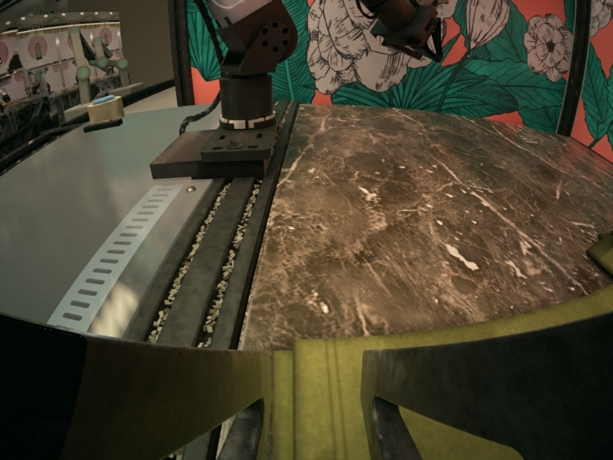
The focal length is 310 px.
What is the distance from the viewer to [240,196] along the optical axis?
26.2 cm

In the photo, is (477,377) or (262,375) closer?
(477,377)

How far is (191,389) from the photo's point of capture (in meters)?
0.025

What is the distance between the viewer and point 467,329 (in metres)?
0.132

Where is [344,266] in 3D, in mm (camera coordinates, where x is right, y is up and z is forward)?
(24, -22, 187)

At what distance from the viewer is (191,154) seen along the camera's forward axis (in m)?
0.296

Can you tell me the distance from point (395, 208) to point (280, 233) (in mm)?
99

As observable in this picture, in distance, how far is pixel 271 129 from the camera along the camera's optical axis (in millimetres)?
329

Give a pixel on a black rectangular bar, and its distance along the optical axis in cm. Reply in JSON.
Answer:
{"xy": [86, 129], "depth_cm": 49.7}

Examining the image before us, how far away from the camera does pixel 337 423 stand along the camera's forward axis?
0.324 feet

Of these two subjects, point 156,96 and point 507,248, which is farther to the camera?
point 156,96

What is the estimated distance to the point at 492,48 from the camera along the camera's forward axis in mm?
514

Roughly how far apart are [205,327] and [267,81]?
0.269 meters

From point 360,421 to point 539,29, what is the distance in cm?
84.3

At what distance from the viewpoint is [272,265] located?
18.8 cm

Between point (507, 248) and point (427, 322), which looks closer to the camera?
point (427, 322)

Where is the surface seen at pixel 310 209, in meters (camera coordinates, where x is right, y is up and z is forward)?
(0.003, 0.016, 0.244)

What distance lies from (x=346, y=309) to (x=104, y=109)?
26.02 inches
